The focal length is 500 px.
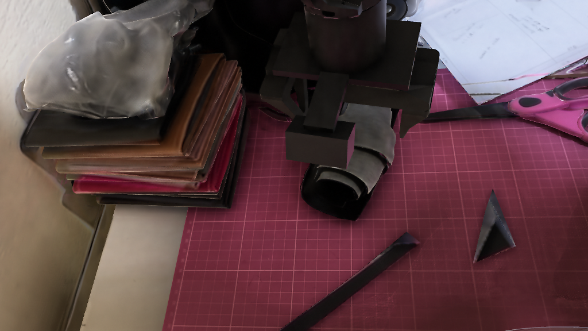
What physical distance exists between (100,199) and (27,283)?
4.00 inches

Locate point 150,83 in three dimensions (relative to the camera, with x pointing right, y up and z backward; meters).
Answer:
(-0.110, 0.063, -0.383)

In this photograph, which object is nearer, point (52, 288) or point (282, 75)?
point (282, 75)

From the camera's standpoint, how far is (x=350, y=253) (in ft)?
1.441

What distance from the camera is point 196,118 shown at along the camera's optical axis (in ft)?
1.357

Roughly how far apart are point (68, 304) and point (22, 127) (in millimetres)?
183

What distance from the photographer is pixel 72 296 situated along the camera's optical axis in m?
0.509

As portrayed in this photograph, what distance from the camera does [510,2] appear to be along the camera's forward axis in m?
0.569

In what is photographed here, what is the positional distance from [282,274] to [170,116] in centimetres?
16.5

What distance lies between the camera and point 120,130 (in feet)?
1.358

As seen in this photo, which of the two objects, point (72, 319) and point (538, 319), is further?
point (72, 319)

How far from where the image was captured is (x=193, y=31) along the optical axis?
17.27 inches

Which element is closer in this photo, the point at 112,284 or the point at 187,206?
the point at 112,284

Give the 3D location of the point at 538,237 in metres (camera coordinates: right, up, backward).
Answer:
(0.208, -0.061, -0.424)

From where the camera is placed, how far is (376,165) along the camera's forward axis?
1.515ft

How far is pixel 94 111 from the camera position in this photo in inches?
15.77

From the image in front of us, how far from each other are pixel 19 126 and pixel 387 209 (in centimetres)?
33.6
